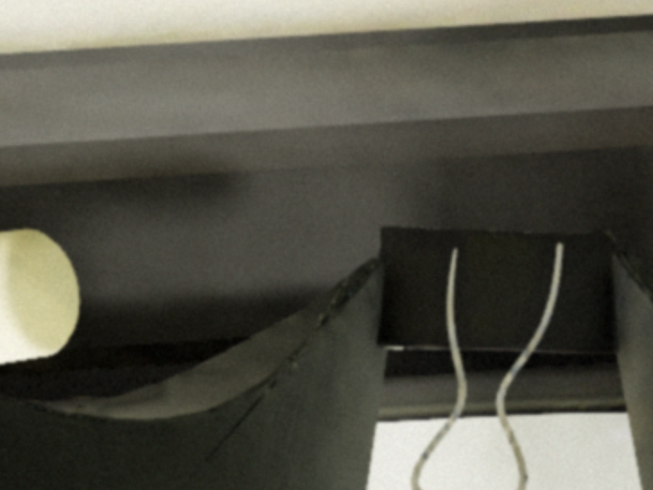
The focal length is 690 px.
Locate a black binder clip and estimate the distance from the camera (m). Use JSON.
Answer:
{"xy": [499, 279], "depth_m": 0.141}

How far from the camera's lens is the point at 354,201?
293 mm

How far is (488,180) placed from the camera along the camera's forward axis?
0.28 meters

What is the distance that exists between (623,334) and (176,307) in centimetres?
22.6

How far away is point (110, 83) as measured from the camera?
0.581ft

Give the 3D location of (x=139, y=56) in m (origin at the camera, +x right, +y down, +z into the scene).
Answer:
(-0.035, -0.039, 0.159)

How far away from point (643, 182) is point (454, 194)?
3.08 inches

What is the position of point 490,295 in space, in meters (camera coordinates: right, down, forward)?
(0.035, 0.010, 0.140)

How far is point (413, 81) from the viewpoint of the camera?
173 millimetres

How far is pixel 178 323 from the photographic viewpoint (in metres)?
0.32

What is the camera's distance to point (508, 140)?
25.5cm

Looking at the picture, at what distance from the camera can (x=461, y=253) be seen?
14.7cm

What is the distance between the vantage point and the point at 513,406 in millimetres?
227
